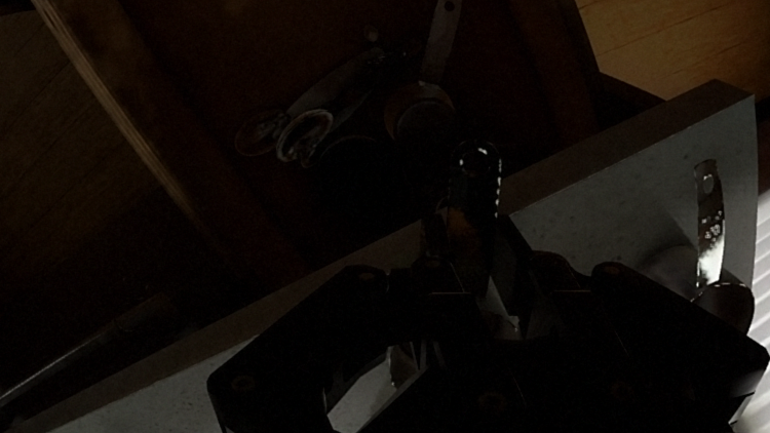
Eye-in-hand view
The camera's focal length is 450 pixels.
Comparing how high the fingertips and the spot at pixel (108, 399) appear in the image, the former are higher.
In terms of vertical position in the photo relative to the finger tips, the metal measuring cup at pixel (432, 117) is further up.
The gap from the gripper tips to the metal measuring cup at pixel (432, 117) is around 16 centimetres.
